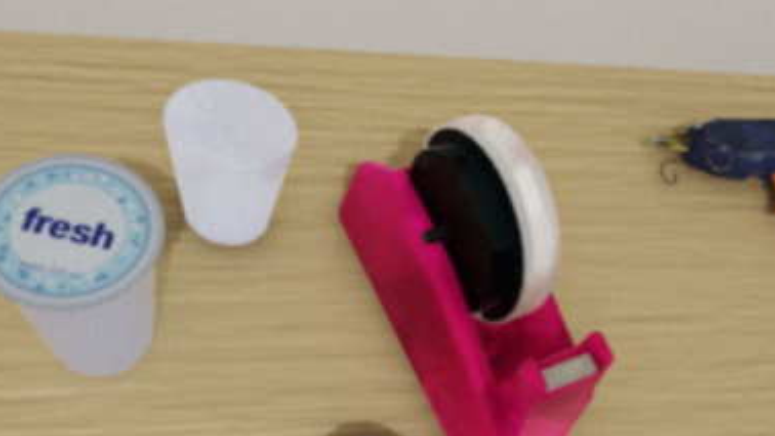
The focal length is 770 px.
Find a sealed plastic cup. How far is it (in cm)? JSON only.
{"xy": [85, 207], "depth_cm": 30.0}
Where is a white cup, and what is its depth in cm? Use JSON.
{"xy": [232, 201], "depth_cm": 36.8}
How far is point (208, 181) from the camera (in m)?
0.35
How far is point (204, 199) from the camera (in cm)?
37.2
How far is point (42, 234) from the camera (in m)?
0.29
